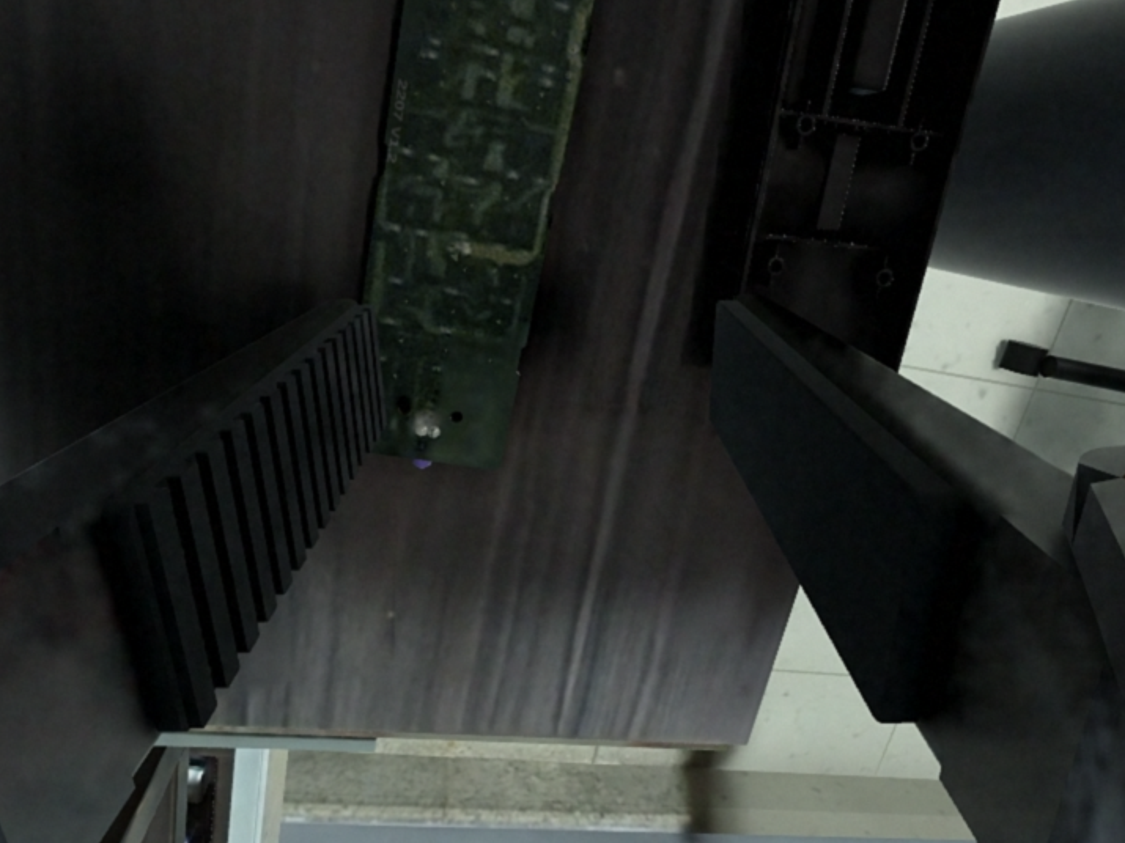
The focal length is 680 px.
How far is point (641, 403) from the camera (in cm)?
17.2
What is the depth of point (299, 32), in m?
0.136
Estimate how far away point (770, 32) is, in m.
0.150
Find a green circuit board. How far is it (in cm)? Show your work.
Position in the image: (524, 55)
Edges: (391, 93), (571, 130)
Apparent size = √((571 - 391)² + (130 - 93)²) = 184 px
True size ≈ 3.7 cm
Distance = focal length · true size / apparent size = 680 · 3.7 / 184 = 13.7 cm
